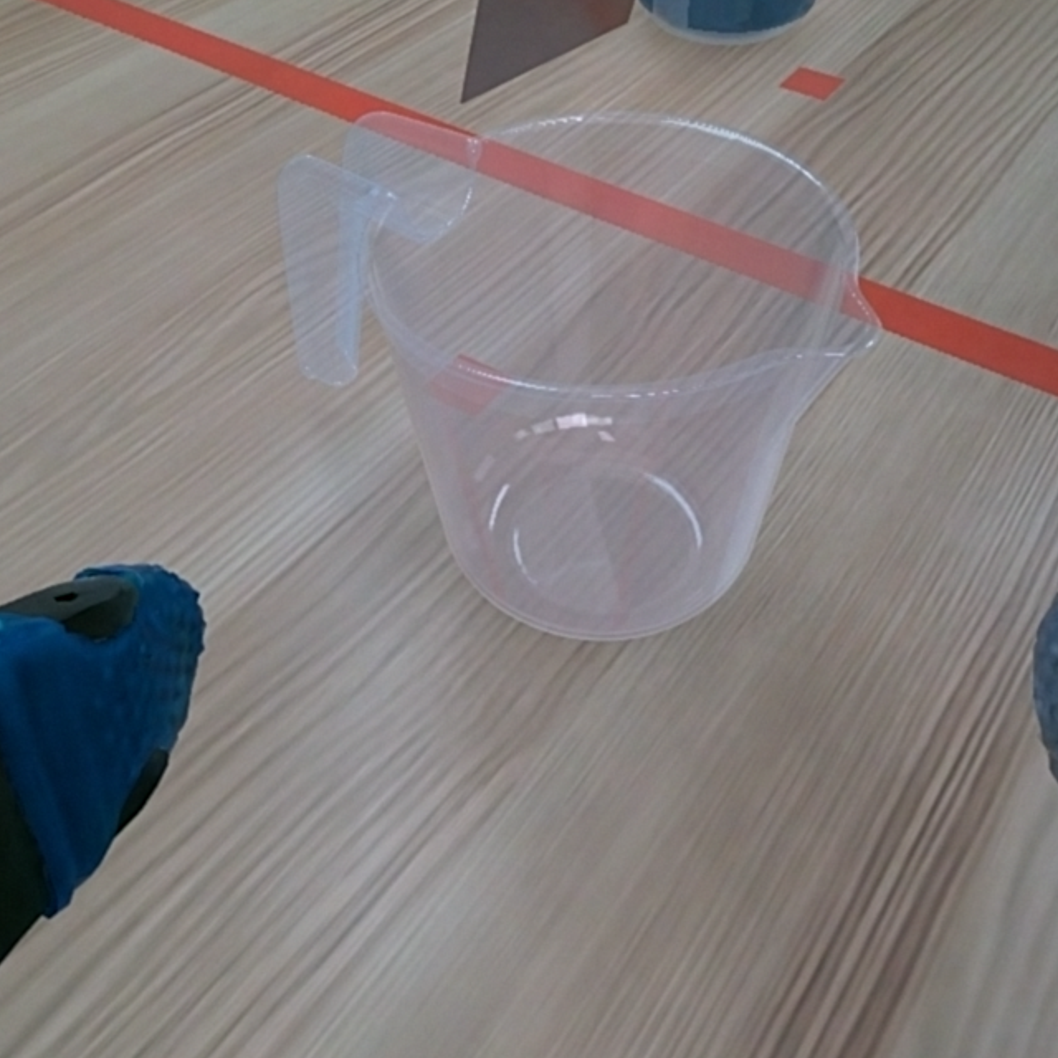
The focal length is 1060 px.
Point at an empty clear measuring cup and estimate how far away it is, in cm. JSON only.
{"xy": [599, 371], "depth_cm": 27.2}
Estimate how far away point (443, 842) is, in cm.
21.7
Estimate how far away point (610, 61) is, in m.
0.43
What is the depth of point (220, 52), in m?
0.44
